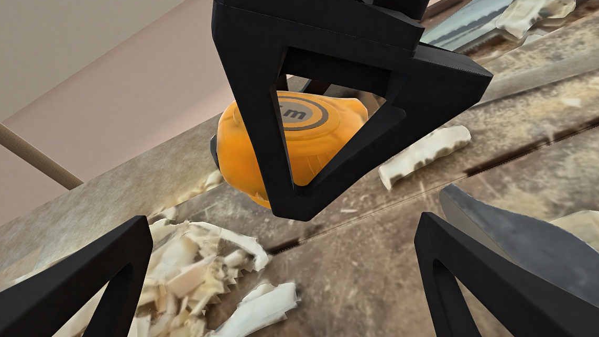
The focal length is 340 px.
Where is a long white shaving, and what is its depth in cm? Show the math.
Location: (239, 326)
Edge pixels: (244, 301), (257, 330)
Apparent size = √((257 − 244)² + (330 − 301)²) = 32 px
Physical size ≈ 2.5 cm
Distance = focal length × physical size / apparent size = 340 × 2.5 / 32 = 26.6 cm
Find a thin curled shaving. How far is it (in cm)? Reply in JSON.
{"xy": [239, 239], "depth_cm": 34.6}
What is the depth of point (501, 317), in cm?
7.1
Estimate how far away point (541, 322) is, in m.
0.060
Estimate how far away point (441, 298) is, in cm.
9.6
